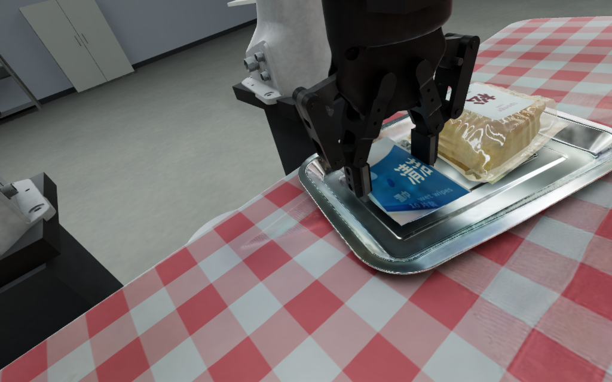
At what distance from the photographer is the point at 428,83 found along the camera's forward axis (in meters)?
0.20

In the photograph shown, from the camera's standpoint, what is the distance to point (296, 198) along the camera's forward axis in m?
0.30

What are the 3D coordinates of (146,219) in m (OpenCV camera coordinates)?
(-0.862, 0.154, 1.615)

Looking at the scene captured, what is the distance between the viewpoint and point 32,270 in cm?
31.1

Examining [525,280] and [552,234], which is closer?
[525,280]

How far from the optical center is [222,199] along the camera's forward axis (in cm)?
160.5

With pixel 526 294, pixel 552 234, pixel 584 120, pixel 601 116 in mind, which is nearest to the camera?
pixel 526 294

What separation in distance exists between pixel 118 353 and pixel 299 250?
0.486 feet

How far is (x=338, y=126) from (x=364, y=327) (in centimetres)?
36.0

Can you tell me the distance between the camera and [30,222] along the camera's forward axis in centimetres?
32.9

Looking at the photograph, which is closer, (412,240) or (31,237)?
(412,240)

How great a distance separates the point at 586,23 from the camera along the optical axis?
487 millimetres

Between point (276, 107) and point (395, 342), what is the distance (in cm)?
38.7

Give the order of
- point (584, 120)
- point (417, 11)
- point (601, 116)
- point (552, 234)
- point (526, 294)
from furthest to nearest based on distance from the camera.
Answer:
1. point (601, 116)
2. point (584, 120)
3. point (552, 234)
4. point (526, 294)
5. point (417, 11)

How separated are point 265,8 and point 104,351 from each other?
1.397 ft

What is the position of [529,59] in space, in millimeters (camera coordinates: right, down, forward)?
(321, -189, 430)

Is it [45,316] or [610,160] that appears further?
[45,316]

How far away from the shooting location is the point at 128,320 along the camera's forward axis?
9.13 inches

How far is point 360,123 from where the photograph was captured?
0.710 feet

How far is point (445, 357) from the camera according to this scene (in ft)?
0.54

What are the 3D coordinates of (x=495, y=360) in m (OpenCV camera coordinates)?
(0.101, 0.090, 0.159)

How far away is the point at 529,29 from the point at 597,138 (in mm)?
385

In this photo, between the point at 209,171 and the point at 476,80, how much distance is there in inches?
66.01
